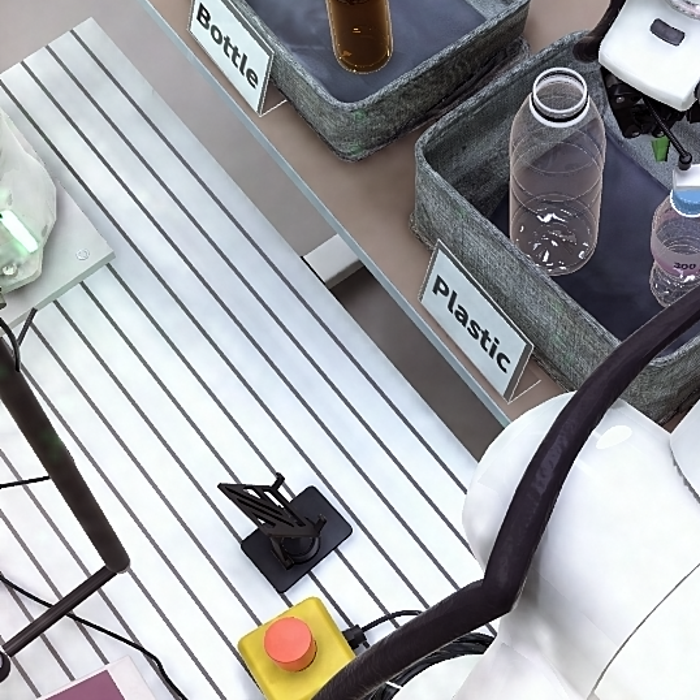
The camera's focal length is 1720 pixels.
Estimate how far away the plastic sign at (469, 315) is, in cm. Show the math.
Actual size ≈ 12.9 cm
Edge pixels: (428, 267), (531, 387)
Apparent size = √((531 − 428)² + (387 − 267)²) = 158 px
Distance from the camera = focal length × actual size / apparent size = 1720 × 12.9 / 158 = 140.4 cm
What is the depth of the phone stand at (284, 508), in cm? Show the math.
Actual size ≈ 8.2 cm
Edge pixels: (240, 548), (312, 485)
Apparent size = √((312 − 240)² + (548 − 485)²) = 96 px
Distance from the camera = focal length × actual size / apparent size = 1720 × 8.2 / 96 = 146.9 cm
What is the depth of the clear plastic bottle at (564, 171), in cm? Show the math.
Actual size ≈ 7.0 cm
Edge pixels: (510, 171), (602, 171)
Apparent size = 602 − 510 = 92 px
Distance from the camera = focal length × actual size / apparent size = 1720 × 7.0 / 92 = 130.9 cm
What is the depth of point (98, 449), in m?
1.540
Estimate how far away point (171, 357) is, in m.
1.580
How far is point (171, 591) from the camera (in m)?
1.476
